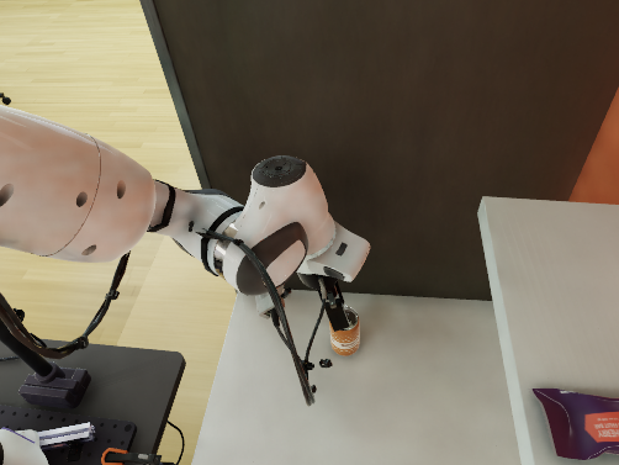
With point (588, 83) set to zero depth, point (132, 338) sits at one hundred thirty-eight centimetres.
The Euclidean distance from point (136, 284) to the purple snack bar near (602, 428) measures two hundred thirteen centimetres.
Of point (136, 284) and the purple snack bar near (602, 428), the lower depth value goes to the purple snack bar near (602, 428).
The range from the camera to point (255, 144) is seventy-six centimetres.
